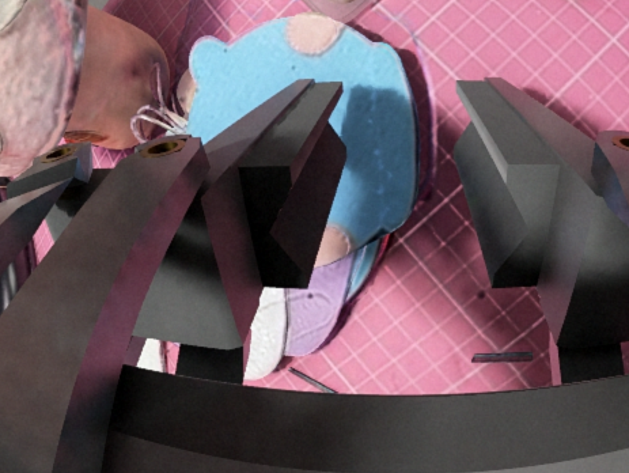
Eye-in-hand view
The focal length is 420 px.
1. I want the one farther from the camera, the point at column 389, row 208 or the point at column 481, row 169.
the point at column 389, row 208
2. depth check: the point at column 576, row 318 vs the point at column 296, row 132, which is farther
the point at column 296, row 132
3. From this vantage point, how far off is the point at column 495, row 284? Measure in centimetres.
6.0 centimeters
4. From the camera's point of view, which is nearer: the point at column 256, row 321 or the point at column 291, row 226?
the point at column 291, row 226
